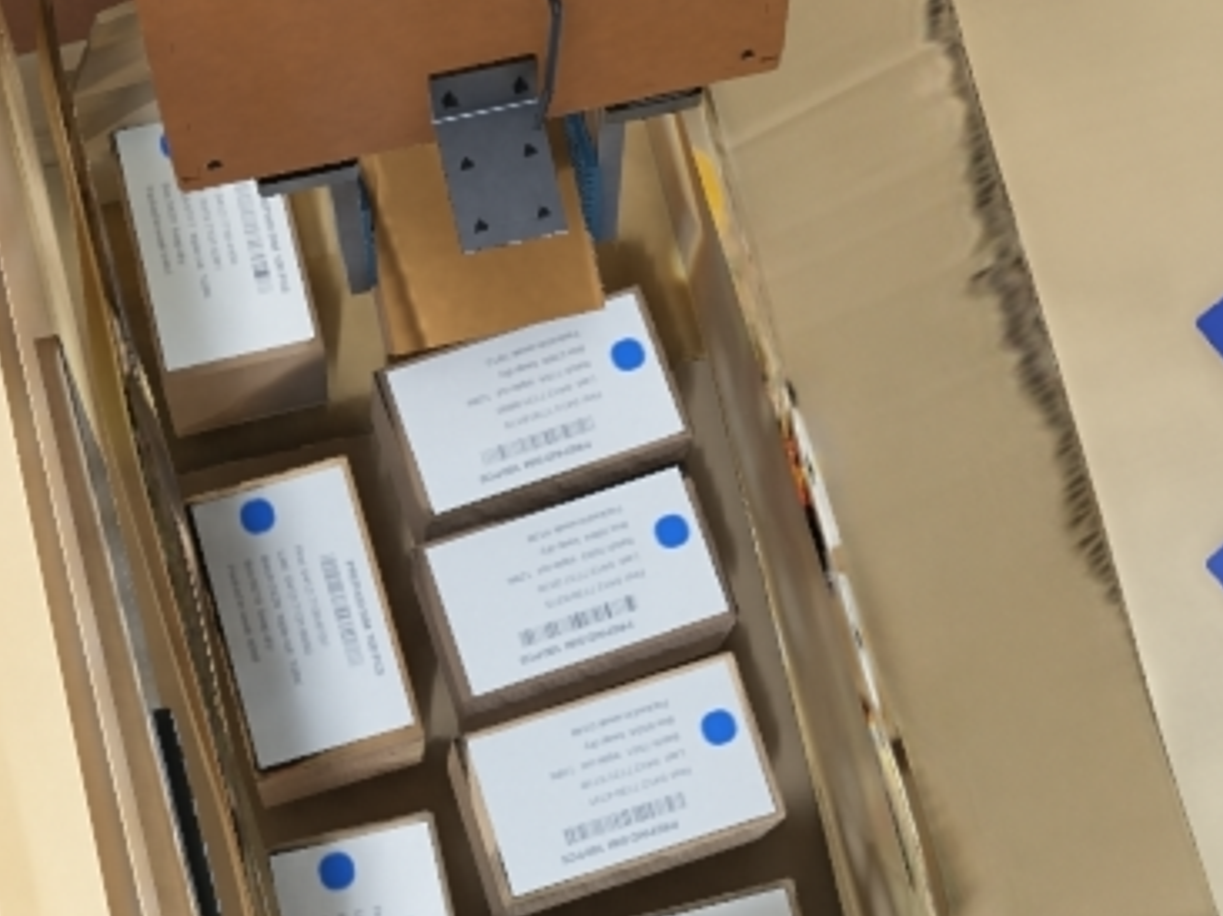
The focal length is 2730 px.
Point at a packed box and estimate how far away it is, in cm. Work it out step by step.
Position in the image: (690, 800)
Opposite edges: (468, 833), (761, 738)
Span in pixels = √((761 - 468)² + (833 - 738)²) = 308 px
Actual span ≈ 8.7 cm
Distance = focal length · actual span / span in pixels = 2730 · 8.7 / 308 = 77.1 cm
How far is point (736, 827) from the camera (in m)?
0.76
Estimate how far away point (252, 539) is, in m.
0.78
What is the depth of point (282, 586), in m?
0.77
